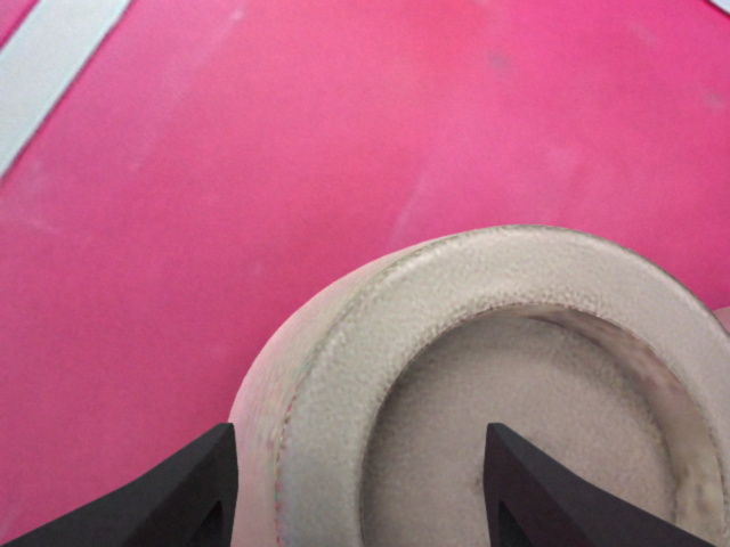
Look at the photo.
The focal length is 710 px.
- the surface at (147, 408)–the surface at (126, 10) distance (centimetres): 16.6
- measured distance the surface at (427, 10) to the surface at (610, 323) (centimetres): 21.2
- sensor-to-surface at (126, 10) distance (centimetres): 30.0
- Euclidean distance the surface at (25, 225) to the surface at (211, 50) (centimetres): 10.5
